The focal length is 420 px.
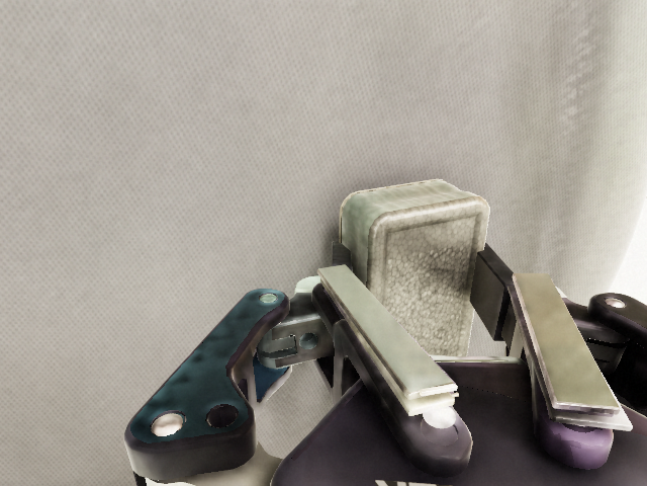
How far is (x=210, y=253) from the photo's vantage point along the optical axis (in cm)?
17.3

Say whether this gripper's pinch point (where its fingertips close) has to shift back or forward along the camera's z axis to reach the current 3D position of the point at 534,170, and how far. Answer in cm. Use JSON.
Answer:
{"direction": "forward", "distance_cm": 2.5}

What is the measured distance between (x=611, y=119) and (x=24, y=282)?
0.859ft

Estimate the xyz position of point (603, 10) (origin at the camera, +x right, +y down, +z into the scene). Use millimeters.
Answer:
(115, -95, 171)

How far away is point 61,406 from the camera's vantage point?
182 mm

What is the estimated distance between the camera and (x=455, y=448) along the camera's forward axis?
0.233 feet

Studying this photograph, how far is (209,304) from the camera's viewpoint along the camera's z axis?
18.3cm

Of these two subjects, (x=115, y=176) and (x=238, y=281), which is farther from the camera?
(x=238, y=281)

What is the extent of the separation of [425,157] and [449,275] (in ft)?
0.179

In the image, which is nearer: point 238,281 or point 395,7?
point 395,7

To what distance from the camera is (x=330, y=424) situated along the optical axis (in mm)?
81

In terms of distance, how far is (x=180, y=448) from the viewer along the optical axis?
74 millimetres

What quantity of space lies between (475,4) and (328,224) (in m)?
0.101

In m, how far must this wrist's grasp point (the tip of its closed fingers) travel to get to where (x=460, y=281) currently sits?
0.023

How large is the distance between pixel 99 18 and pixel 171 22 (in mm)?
21

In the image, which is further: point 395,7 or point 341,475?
point 395,7

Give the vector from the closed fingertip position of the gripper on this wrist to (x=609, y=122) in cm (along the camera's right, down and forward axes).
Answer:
(10.0, -6.5, 2.4)

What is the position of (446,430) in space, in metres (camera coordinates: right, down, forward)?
(0.022, 0.034, 0.075)

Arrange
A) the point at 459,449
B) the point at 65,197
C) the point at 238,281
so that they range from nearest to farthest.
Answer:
the point at 459,449, the point at 65,197, the point at 238,281

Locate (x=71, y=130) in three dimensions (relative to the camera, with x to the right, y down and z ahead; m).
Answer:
(-0.085, -0.038, 0.142)

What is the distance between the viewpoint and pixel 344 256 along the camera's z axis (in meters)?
0.152

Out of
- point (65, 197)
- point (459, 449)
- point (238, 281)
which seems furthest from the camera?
point (238, 281)

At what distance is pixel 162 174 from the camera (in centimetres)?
15.5

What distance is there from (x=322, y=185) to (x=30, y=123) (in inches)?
4.09

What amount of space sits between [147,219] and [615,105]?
0.213m

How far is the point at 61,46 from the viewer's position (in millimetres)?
131

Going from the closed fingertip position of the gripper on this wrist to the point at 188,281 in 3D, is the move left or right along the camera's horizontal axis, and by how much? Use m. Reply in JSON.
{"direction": "left", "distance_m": 0.091}
